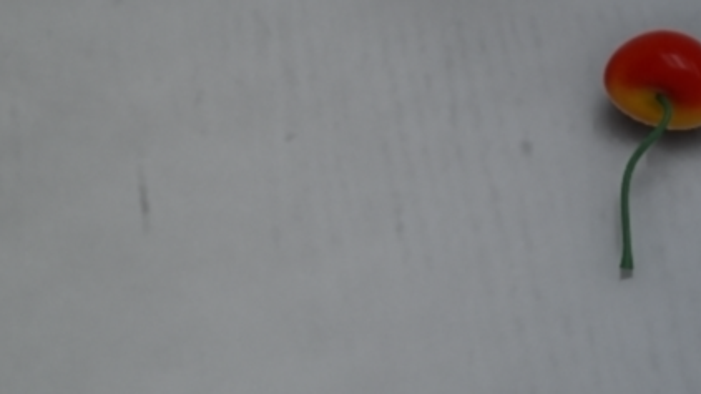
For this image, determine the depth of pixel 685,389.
Approximately 0.657 metres.
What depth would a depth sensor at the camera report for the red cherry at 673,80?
Approximately 0.681 metres.
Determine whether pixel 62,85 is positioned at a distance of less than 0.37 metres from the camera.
No.
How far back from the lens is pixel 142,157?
Approximately 0.705 metres.
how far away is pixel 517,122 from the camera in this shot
Approximately 0.702 metres.
